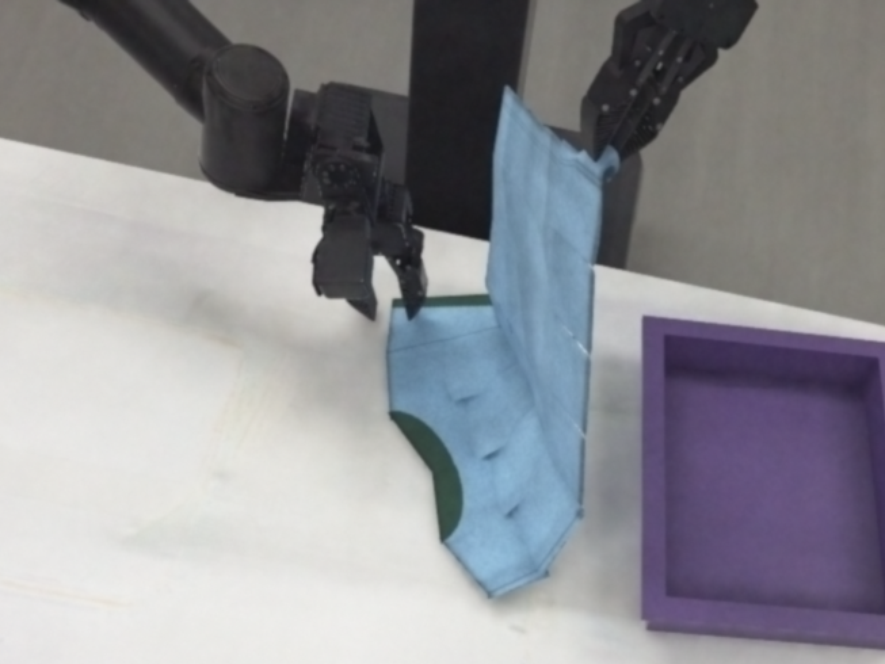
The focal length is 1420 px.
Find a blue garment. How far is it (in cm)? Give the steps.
Location: (508, 431)
Edge pixels: (471, 575), (518, 97)
Span in pixels = √((518 - 471)² + (575 - 97)²) = 480 px
Physical span ≈ 45.3 cm
Depth = focal length × physical span / span in pixels = 1420 × 45.3 / 480 = 134.0 cm
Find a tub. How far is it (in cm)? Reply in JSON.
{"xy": [781, 523], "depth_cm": 143.7}
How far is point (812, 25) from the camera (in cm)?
304.5
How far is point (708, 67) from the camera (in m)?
1.098
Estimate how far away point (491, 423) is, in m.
1.429
